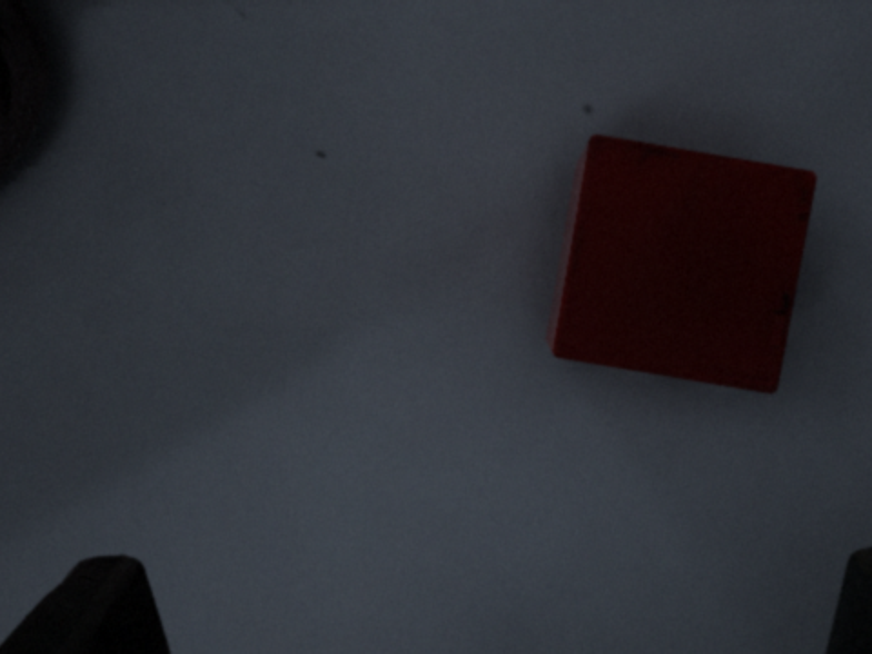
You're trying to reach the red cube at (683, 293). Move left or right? right
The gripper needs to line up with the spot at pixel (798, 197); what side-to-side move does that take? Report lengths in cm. 6.3 to the right
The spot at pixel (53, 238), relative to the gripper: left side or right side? left
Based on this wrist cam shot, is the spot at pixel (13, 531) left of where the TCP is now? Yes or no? Yes
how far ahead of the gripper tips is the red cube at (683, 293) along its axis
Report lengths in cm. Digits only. 11.2
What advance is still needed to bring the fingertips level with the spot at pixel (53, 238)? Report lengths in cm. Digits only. 16.3
